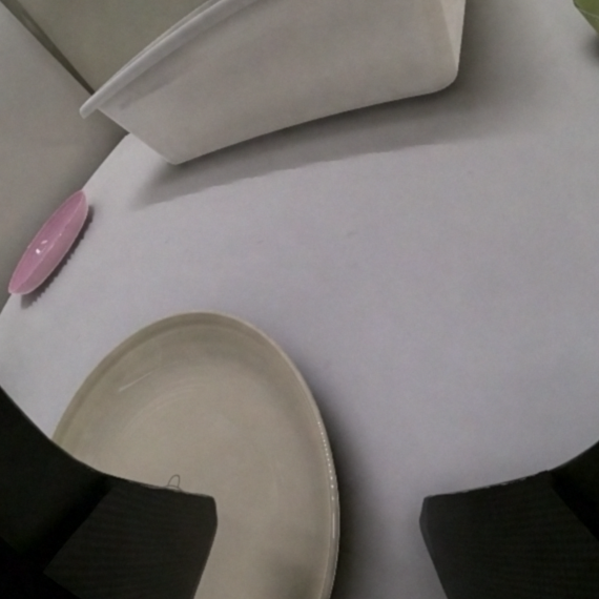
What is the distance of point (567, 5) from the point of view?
0.231m

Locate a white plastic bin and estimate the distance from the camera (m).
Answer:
[181,96], 0.308 m

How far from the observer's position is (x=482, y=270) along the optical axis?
15.2cm

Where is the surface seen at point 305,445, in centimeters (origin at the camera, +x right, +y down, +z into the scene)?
(0.2, 5.5, 14.1)

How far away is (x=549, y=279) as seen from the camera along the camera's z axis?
13.3cm

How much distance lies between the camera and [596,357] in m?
0.107

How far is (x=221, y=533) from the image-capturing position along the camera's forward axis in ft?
0.464

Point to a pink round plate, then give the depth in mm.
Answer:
(53, 252), 455 mm

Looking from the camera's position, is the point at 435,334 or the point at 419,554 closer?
the point at 419,554

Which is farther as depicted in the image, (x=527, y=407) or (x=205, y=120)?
(x=205, y=120)

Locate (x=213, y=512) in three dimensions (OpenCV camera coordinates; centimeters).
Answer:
(-2.4, 5.9, 9.7)

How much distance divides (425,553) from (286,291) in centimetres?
14.2

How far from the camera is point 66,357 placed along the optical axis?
12.33 inches

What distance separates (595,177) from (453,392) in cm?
12.4

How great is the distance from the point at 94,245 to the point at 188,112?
0.704 ft

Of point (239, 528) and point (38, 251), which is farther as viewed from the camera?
point (38, 251)

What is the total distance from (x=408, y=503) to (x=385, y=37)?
0.832 ft

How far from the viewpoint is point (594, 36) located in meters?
0.191

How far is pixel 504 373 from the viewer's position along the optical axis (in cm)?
12.4
